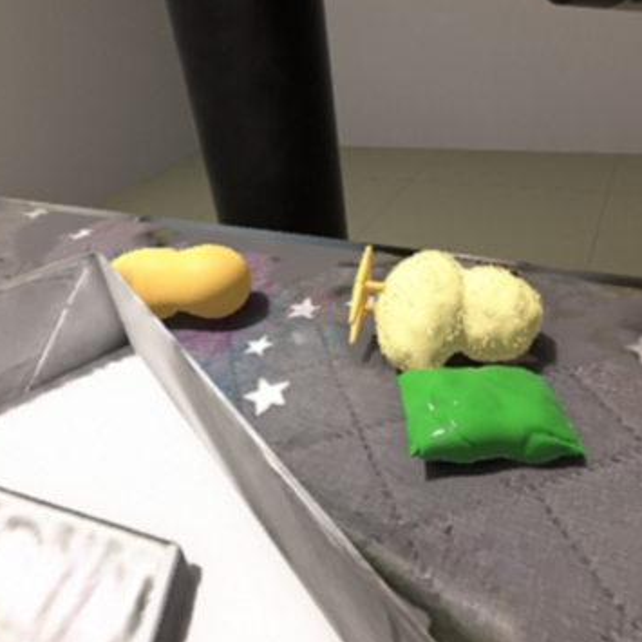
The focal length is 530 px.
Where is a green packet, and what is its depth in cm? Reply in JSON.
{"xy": [478, 407], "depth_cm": 21.1}
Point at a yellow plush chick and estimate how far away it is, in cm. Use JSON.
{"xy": [442, 322], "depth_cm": 24.4}
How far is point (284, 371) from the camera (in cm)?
28.6
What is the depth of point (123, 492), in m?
0.229
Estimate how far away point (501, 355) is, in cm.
25.2
